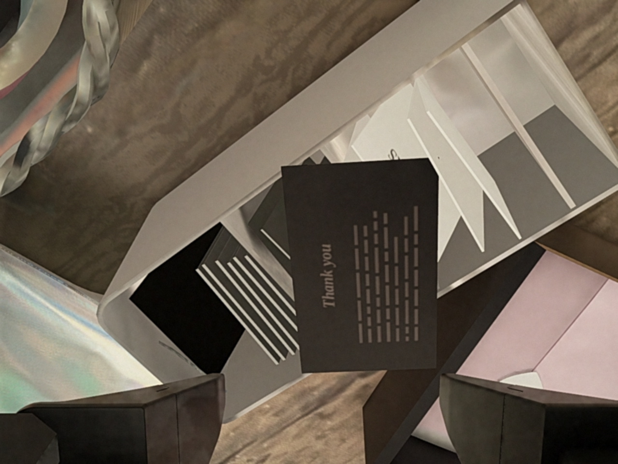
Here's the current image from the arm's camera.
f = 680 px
**Question:** What's the as-the-crow-flies distance from the surface at x=158, y=362 to the black thank-you card at x=354, y=296? Measure in inches. Return JSON.
**Answer:** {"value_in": 3.5}

**Question:** The surface at x=18, y=426 is how far from the camera? Measure in inches. Return JSON.
**Answer:** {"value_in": 5.1}

**Question:** Of the black thank-you card at x=354, y=296 and the surface at x=109, y=67, which is a longer way from the camera? Return JSON.
**Answer:** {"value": "black thank-you card at x=354, y=296"}

**Question:** At what distance from the camera does the surface at x=158, y=362 appear? Measure in inches. Return JSON.
**Answer:** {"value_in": 11.1}

**Question:** Relative to the camera, is the surface at x=360, y=368 farther off than the surface at x=21, y=447? Return JSON.
**Answer:** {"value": true}

**Question:** Depth reading at the surface at x=259, y=321? Measure in inches. Return JSON.
**Answer:** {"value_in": 11.2}

**Question:** Let me check the distance from the surface at x=109, y=67 to the surface at x=21, y=447. Measure in inches. Return JSON.
**Answer:** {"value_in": 4.1}

